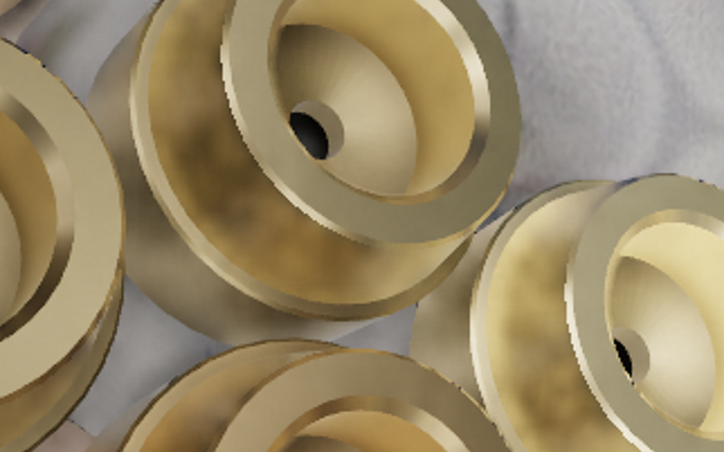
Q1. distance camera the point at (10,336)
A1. 10.4 cm.

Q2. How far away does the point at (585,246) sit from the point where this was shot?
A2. 13.4 cm.

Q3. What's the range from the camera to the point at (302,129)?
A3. 15.5 cm.

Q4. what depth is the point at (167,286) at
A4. 13.6 cm.

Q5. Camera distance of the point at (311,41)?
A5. 14.1 cm.

